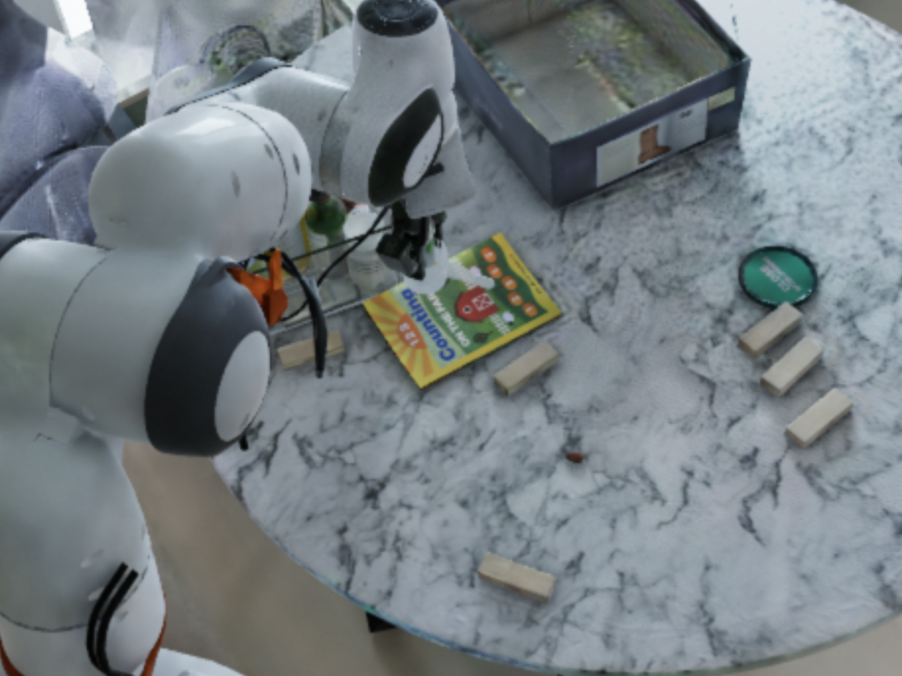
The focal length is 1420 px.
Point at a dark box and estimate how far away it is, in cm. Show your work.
Pixel: (572, 46)
Edges: (473, 112), (704, 8)
Size in pixels = √((704 − 473)² + (112 − 8)²) = 253 px
Actual size ≈ 30.7 cm
Distance from the camera = focal length × actual size / size in pixels = 1420 × 30.7 / 253 = 172.3 cm
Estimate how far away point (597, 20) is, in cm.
191.1
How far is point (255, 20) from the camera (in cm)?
294.7
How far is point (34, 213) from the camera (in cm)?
223.0
